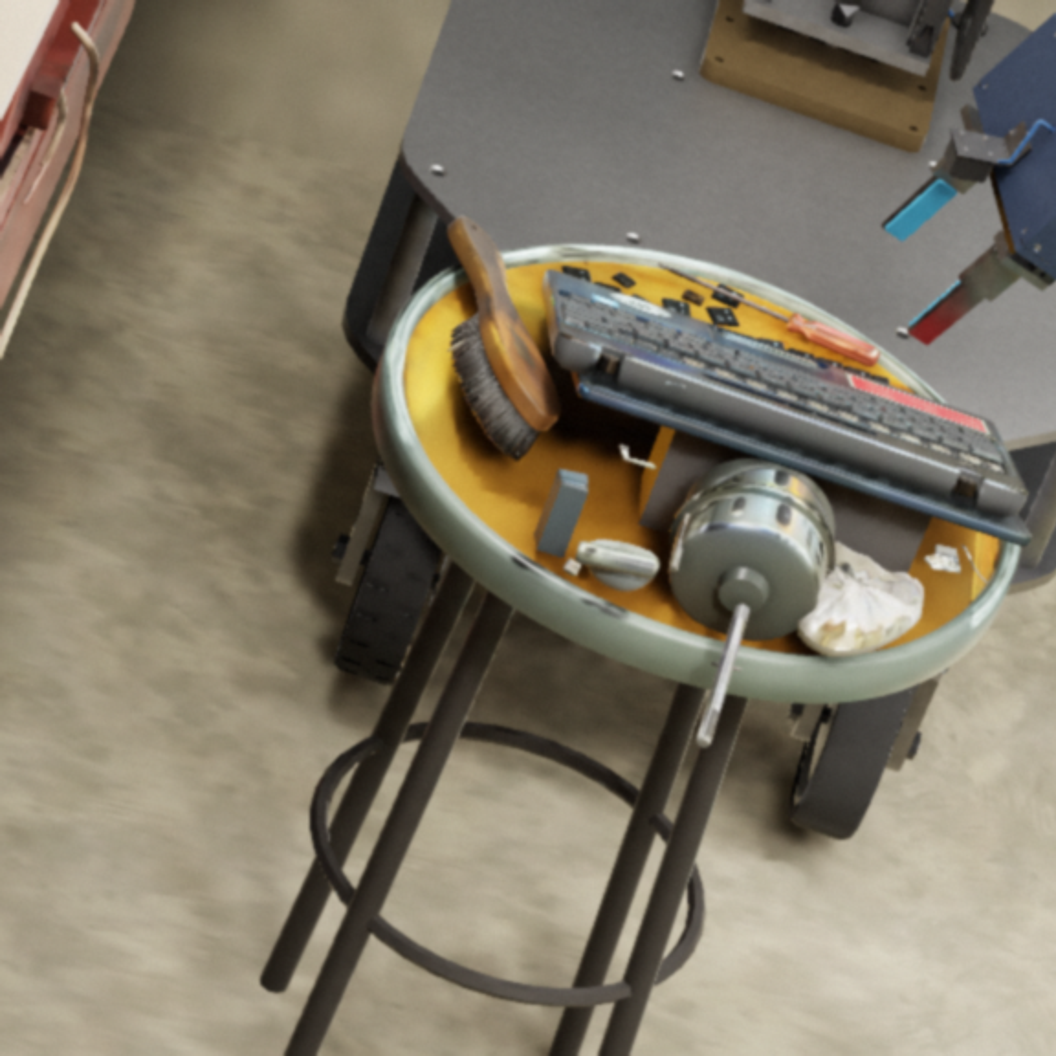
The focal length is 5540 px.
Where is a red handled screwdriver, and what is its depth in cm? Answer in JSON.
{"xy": [818, 332], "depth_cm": 344.6}
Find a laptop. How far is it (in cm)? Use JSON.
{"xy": [629, 343], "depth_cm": 319.6}
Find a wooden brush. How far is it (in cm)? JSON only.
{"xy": [505, 380], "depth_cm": 320.9}
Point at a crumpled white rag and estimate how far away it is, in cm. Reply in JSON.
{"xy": [871, 600], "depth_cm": 317.2}
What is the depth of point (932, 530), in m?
3.336
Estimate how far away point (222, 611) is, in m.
3.971
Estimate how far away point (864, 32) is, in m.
3.983
